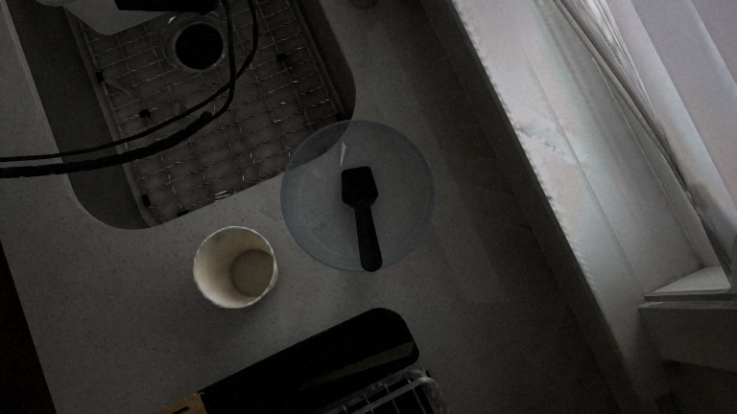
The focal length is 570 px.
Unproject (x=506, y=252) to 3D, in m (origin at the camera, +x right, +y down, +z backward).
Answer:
(0.174, 0.058, -0.717)

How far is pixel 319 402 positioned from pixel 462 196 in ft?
1.066

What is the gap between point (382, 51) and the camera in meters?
0.765

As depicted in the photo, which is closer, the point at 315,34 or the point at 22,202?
the point at 22,202

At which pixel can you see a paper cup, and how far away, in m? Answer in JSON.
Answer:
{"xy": [246, 260], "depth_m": 0.711}

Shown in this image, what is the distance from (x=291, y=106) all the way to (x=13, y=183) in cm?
44.4

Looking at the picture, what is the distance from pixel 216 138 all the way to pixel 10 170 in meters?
0.451

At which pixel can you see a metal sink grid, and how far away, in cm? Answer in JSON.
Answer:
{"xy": [281, 59], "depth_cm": 99.3}

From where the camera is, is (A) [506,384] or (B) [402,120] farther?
(B) [402,120]

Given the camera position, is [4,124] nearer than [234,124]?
Yes

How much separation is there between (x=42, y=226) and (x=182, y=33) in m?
0.481

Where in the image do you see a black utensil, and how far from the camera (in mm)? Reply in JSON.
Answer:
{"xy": [365, 186], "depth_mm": 726}

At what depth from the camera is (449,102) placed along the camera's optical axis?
0.752m

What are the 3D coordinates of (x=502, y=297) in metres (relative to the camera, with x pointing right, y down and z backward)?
(0.167, 0.113, -0.707)

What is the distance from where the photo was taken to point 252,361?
0.694m

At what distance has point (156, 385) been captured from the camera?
2.263 feet

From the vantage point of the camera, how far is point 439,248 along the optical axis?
71.8 cm

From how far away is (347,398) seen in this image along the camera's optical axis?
0.687 meters

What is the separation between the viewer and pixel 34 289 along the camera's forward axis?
0.710 m

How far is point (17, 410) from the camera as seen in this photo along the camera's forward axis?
1.555 metres
